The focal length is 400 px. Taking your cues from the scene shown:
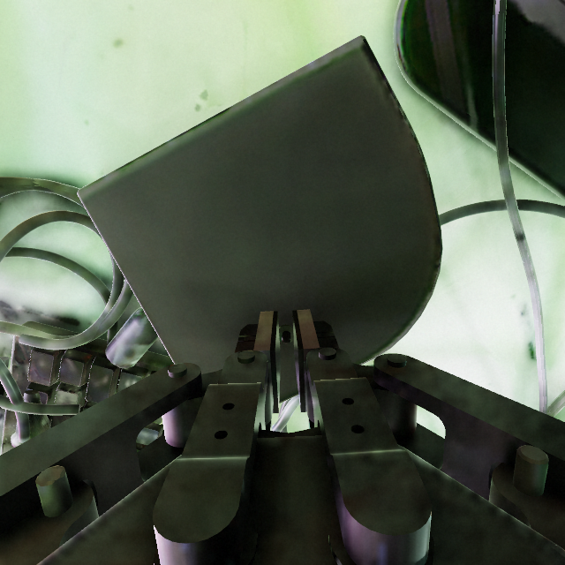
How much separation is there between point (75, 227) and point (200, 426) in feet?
0.718

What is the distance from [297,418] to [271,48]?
0.795ft

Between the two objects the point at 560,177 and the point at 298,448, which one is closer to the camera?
the point at 298,448

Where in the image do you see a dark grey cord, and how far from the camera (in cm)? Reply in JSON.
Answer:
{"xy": [503, 161], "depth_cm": 19.3}

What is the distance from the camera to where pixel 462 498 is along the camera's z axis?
0.065 meters

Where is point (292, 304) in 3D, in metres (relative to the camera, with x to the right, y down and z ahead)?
(0.004, 0.009, 0.167)

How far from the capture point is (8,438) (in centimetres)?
27.8

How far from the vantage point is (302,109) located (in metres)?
0.145

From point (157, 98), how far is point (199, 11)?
5.1 centimetres

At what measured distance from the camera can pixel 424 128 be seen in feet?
0.770

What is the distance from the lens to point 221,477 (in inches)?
2.37

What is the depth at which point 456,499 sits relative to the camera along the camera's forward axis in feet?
0.212

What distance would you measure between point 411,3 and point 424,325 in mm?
188

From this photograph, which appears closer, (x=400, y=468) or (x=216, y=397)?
(x=400, y=468)

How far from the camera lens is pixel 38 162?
0.240 metres

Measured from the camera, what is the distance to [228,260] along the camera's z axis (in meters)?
0.162

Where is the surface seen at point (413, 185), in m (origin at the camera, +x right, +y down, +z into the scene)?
(0.051, -0.037, 0.153)

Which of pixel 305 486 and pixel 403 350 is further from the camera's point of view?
pixel 403 350
